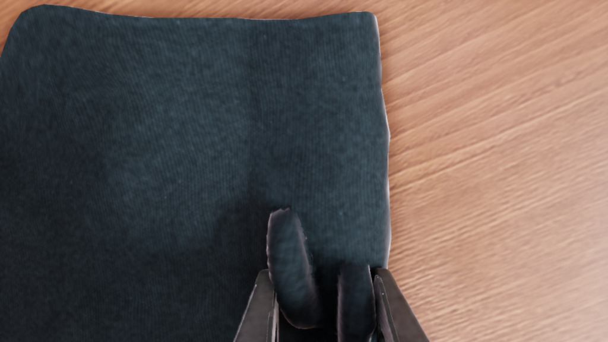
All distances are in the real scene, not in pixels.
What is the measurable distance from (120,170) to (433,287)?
0.11 m

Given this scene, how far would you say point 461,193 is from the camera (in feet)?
0.43

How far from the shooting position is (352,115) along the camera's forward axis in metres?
0.11

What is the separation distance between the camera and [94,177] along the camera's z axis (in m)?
0.13

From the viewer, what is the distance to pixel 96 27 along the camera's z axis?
0.426ft

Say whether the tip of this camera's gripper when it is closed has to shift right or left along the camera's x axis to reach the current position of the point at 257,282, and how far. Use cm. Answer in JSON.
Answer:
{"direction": "left", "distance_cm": 1.8}

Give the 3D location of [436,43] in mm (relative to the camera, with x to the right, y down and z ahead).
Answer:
(43, -41, 127)

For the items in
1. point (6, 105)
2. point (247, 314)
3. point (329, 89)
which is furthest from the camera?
point (6, 105)

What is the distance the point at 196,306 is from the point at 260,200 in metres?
0.04

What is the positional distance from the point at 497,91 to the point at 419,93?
2.4 cm

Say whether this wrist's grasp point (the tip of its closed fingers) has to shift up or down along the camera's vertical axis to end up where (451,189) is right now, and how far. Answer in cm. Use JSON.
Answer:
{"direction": "up", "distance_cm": 2.6}

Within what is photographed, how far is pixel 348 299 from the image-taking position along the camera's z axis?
0.10 m

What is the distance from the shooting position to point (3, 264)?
0.463 ft

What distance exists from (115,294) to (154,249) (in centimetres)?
2.2

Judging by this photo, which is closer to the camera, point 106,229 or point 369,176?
point 369,176

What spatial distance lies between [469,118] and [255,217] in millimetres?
76

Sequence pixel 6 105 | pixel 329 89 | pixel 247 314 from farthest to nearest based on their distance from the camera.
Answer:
pixel 6 105 → pixel 329 89 → pixel 247 314

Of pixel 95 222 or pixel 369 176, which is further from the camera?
pixel 95 222

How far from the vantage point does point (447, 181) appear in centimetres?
13.1

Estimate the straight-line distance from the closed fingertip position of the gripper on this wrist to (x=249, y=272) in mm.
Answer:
27

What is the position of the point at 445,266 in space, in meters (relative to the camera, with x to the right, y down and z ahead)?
(0.048, 0.032, 0.134)

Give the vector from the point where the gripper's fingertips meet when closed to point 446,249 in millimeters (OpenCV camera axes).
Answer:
(42, -6, 17)

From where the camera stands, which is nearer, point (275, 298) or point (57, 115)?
point (275, 298)

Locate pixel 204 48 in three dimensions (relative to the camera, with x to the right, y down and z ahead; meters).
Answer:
(-0.032, -0.039, 0.125)

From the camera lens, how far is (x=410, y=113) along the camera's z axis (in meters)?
0.13

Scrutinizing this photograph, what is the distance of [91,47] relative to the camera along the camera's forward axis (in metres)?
0.13
